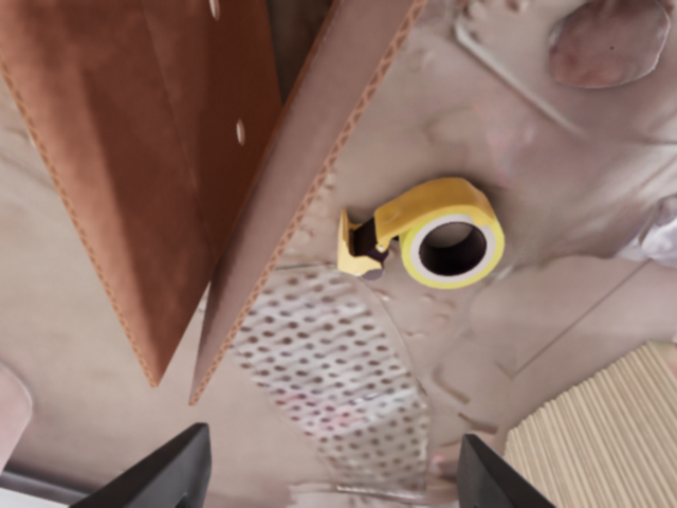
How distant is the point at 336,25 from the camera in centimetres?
17.2

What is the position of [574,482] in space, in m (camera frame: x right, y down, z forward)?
(0.311, 0.300, 0.605)

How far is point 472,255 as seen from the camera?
510mm

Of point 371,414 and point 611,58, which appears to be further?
point 371,414

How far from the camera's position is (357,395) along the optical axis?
0.705 metres

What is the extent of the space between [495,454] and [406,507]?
2.585ft

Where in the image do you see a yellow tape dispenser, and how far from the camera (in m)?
(418, 213), 0.459 m

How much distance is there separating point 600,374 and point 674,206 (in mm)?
281

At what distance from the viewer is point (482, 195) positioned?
490 mm

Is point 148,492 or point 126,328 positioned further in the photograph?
point 126,328

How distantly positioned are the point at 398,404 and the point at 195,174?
0.576 metres

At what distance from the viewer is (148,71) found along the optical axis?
18.8 centimetres

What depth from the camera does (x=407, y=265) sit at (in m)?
0.499

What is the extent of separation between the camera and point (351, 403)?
716 mm

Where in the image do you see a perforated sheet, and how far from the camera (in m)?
(310, 366), 0.674 m

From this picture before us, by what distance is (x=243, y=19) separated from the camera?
33.2 cm

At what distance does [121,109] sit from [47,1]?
0.040 metres

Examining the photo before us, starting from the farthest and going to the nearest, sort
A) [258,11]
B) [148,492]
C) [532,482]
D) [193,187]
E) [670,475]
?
[532,482]
[670,475]
[258,11]
[193,187]
[148,492]

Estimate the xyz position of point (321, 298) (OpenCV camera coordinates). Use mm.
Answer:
(-22, 57, 597)
